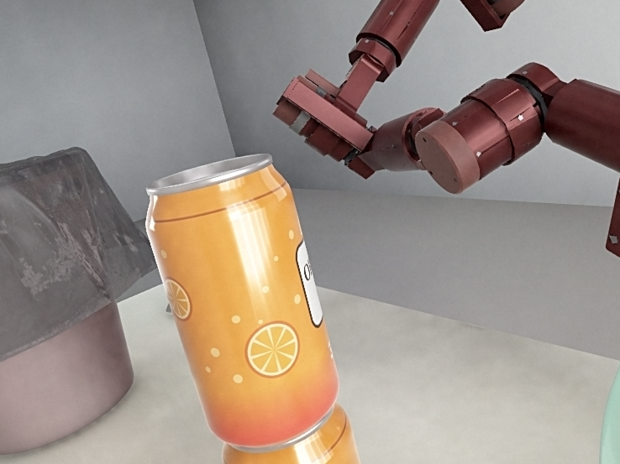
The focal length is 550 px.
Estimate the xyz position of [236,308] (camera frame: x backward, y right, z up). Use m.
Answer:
(-0.222, -0.029, -0.030)

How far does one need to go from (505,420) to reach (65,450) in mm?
383

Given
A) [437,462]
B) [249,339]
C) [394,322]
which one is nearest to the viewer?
[249,339]

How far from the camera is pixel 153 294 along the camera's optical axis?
0.903 m

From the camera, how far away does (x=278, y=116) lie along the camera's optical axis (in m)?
0.720

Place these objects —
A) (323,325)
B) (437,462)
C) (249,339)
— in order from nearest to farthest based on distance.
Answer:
1. (249,339)
2. (323,325)
3. (437,462)

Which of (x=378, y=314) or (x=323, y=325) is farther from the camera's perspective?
(x=378, y=314)

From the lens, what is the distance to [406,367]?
20.08 inches

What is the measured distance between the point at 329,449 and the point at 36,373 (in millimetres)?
366

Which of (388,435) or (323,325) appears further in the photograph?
(388,435)

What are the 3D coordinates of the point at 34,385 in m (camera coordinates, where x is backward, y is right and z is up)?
(-0.519, -0.247, -0.137)

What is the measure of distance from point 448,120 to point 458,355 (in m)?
0.231

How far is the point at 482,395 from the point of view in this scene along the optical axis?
0.442 meters

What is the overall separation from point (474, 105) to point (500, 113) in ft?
0.065

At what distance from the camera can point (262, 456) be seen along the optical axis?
9.85 inches

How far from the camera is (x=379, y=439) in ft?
1.392

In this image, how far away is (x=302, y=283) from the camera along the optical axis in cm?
23.6

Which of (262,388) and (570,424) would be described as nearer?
(262,388)

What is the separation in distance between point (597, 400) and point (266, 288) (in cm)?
30.4

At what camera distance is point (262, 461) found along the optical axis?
0.820 feet

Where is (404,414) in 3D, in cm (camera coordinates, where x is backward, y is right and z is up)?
(-44.4, 7.5, -14.3)

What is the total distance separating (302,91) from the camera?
681mm

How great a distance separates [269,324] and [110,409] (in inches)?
16.39
